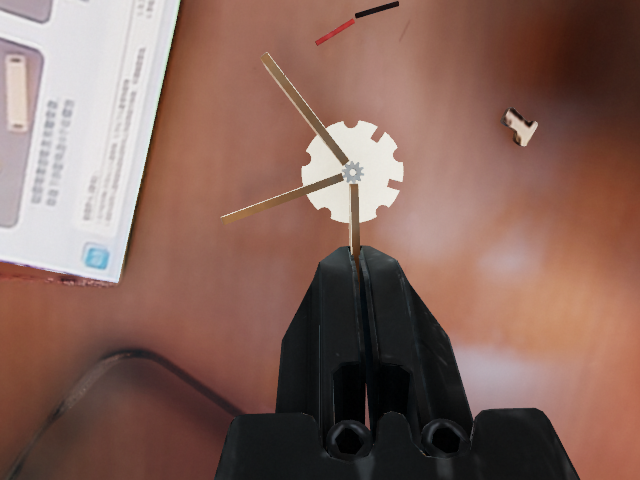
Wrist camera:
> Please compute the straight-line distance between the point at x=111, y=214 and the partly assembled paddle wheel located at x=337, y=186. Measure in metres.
Best guess: 0.077 m.
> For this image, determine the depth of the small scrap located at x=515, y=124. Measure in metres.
I'd say 0.137 m.
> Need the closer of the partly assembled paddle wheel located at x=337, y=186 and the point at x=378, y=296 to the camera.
The point at x=378, y=296 is closer.
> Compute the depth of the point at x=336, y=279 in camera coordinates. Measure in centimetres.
Somewhere near 9.2 cm.
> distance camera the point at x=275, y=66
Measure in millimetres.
109 mm or so.
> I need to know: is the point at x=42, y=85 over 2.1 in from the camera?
Yes
